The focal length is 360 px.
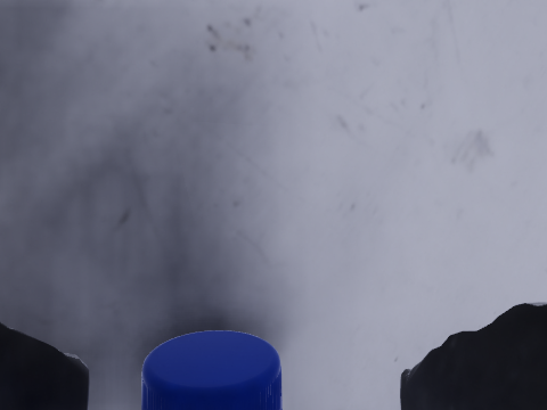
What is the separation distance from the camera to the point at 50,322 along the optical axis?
0.091 metres

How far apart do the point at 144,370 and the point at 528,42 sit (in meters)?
0.177

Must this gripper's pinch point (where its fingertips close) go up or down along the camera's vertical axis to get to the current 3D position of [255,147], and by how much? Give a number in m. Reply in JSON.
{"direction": "up", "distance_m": 0.047}

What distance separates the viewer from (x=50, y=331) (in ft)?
0.300

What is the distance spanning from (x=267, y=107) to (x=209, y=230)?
41 mm

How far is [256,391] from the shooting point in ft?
0.227

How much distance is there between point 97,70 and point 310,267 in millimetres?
85

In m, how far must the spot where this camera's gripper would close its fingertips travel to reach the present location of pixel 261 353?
0.012

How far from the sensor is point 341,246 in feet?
0.404

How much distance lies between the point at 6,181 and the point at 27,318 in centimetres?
3.5

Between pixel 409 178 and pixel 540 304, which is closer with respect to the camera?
pixel 540 304

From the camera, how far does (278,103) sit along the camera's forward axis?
0.112 metres

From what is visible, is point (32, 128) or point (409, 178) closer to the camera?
point (32, 128)

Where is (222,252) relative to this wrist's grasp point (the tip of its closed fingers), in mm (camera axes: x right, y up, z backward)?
(-10, 15, -38)

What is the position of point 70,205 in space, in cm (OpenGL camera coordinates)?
(-5.4, 0.0, -9.2)

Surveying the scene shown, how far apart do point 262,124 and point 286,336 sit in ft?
0.222

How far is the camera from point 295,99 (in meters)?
0.114

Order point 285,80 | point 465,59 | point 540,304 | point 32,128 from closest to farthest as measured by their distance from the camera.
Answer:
1. point 540,304
2. point 32,128
3. point 285,80
4. point 465,59

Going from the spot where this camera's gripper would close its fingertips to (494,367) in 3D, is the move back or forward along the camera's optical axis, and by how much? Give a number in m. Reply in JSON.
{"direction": "back", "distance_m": 0.023}

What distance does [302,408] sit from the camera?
121 millimetres

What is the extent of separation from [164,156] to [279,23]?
54mm

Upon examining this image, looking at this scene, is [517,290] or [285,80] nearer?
[285,80]

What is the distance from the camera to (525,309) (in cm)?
4.2

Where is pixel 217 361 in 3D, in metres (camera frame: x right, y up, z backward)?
(-0.012, -0.033, -0.077)

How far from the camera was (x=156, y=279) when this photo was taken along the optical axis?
10.1 centimetres

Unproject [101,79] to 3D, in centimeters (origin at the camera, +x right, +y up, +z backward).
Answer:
(-4.6, 3.3, -9.3)

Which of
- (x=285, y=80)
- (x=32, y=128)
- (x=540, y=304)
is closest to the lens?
(x=540, y=304)
